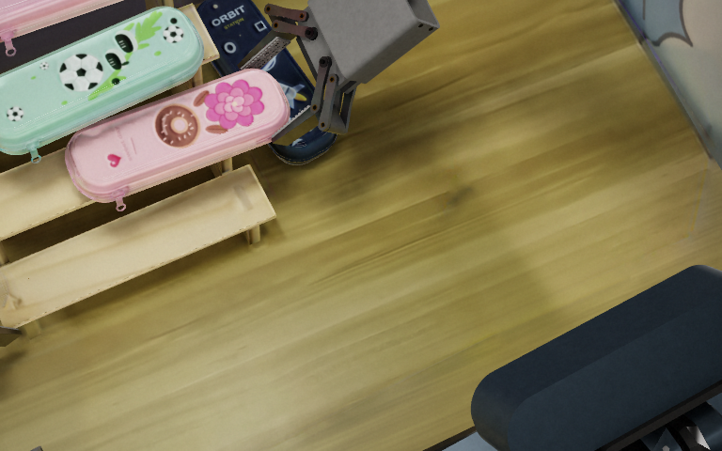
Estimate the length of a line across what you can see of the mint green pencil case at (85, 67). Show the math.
Physical size: about 7.6 cm
Edge pixels: (72, 43), (111, 114)
Size in the image = sqrt((111 - 72)^2 + (114 - 43)^2) = 81 px
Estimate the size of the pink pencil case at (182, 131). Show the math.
Physical size: about 22.0 cm
Edge pixels: (73, 182), (281, 86)
Size in the image = sqrt((281 - 73)^2 + (182 - 86)^2) = 229 px
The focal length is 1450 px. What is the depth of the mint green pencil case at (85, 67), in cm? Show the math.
Distance from the camera = focal length * physical size / size in the image = 1450 * 7.6 / 81 = 136.0 cm
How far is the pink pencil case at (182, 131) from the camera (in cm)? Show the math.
Distance from the camera = focal length * physical size / size in the image = 1450 * 22.0 / 229 = 139.3 cm
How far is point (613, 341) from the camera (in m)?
0.696
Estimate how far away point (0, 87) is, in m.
1.327
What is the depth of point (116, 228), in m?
1.453
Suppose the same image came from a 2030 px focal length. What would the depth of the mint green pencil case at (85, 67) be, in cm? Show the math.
Distance from the camera = focal length * physical size / size in the image = 2030 * 7.6 / 81 = 190.5 cm
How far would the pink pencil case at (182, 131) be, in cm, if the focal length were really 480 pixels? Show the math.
Distance from the camera = focal length * physical size / size in the image = 480 * 22.0 / 229 = 46.1 cm
